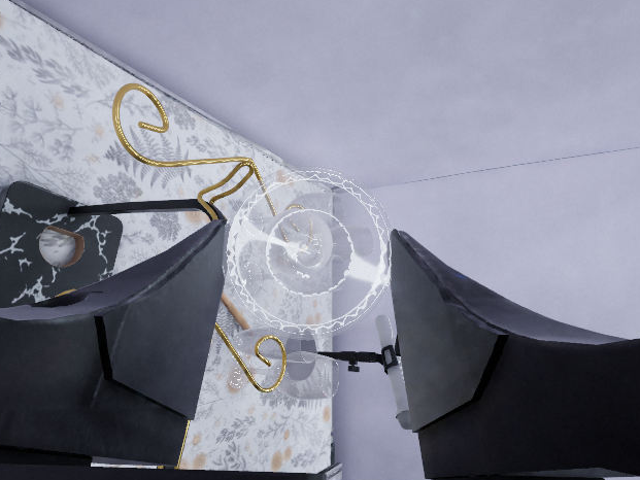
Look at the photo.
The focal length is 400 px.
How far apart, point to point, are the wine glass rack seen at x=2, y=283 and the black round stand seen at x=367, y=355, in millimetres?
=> ~630 mm
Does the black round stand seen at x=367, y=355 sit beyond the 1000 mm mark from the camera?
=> No
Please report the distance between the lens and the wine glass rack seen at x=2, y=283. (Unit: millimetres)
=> ~421 mm
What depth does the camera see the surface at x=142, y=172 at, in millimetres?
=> ~609 mm
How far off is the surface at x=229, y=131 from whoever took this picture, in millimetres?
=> ~812 mm
